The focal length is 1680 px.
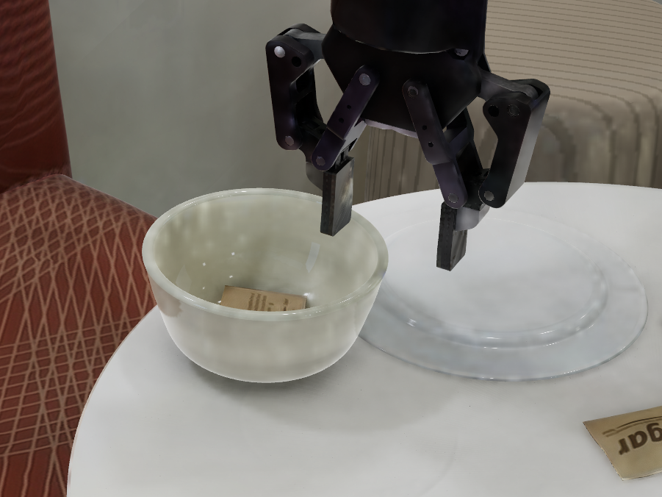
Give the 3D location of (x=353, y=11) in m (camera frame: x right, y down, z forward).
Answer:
(0.010, -0.109, 0.774)

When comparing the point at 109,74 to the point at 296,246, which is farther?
the point at 109,74

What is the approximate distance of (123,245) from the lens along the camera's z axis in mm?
1535

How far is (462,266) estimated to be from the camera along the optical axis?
99.5 centimetres

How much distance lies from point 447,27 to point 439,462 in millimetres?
225

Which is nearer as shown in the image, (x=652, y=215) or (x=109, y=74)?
(x=652, y=215)

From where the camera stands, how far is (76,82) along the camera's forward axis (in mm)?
1875

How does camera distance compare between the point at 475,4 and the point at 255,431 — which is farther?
the point at 255,431

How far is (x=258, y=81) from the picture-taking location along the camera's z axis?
209.5 cm

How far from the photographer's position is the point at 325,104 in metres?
2.208

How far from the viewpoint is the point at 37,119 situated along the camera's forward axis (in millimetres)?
1617

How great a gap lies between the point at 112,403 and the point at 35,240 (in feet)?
2.199

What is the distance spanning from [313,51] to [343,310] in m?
0.133

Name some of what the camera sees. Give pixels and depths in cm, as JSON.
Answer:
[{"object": "bowl", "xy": [270, 219], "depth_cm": 95.8}, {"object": "brown sugar packet", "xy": [645, 437], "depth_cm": 86.8}]

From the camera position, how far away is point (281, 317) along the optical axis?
2.773ft

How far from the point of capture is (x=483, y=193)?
0.811m

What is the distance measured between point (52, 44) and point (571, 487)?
938mm

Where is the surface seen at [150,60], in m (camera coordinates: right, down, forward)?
(-0.209, -0.217, 1.945)
